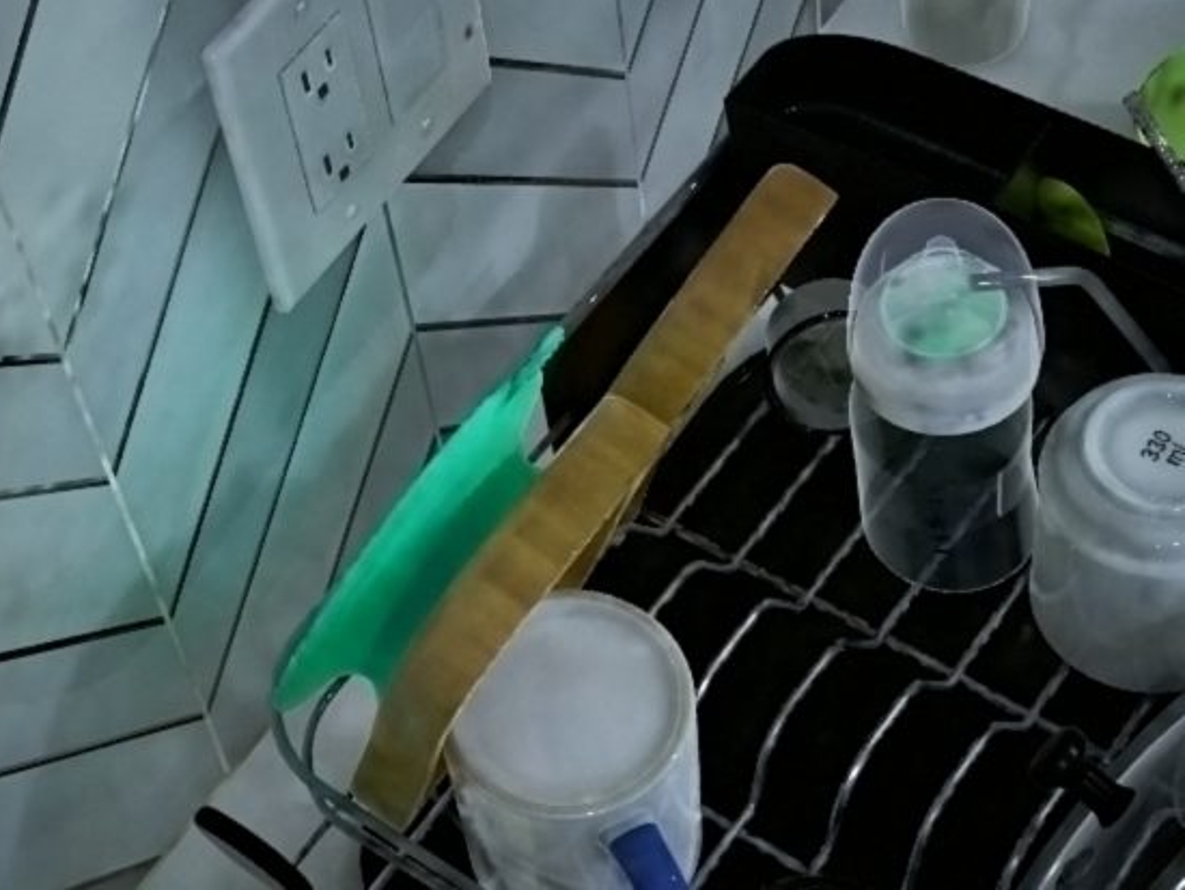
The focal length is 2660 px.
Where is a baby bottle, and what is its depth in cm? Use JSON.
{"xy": [972, 505], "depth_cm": 91.3}
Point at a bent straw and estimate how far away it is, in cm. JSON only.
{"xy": [1114, 313], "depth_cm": 90.0}
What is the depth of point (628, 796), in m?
0.819
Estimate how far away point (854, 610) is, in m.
1.020
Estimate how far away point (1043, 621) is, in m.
0.935
